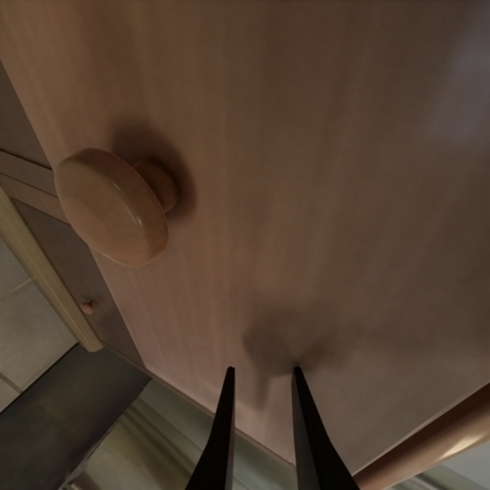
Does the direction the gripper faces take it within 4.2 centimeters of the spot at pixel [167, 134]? No
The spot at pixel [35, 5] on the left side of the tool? Yes
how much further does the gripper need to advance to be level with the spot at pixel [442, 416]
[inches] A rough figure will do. 2 inches
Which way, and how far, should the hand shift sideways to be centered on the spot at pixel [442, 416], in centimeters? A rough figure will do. 16 centimeters to the right
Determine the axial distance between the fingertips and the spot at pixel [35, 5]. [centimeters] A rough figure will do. 2 centimeters
